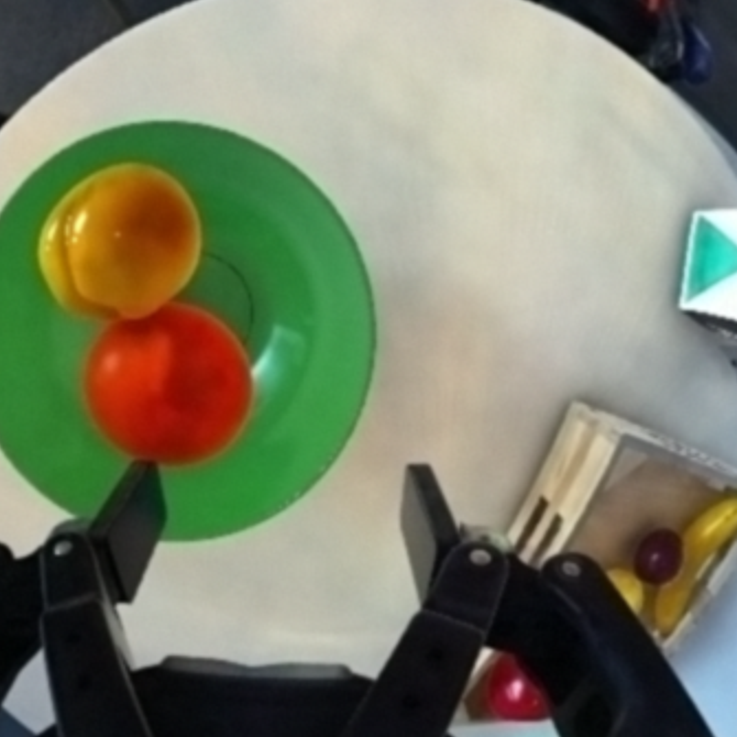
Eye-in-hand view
Check which of the yellow fruit toy at (133, 225) and the yellow banana toy at (707, 533) is farther from the camera. The yellow banana toy
Check which of the dark purple plum toy at (654, 551) and the spot at (3, 141) is farther from the camera. The dark purple plum toy at (654, 551)
Check which of the spot at (579, 284) and the spot at (115, 416) is farther from the camera. The spot at (579, 284)
Check which of the red-orange fruit toy at (181, 388) and the spot at (526, 357) is farther from the camera. The spot at (526, 357)
Check which of the spot at (192, 663) and the spot at (469, 322) is farther from the camera. The spot at (469, 322)
Compute the norm of the vector from the red-orange fruit toy at (181, 388) to the spot at (3, 141). Answer in metres. 0.184 m
Give me the depth of the spot at (84, 542). Answer in metres. 0.074 m
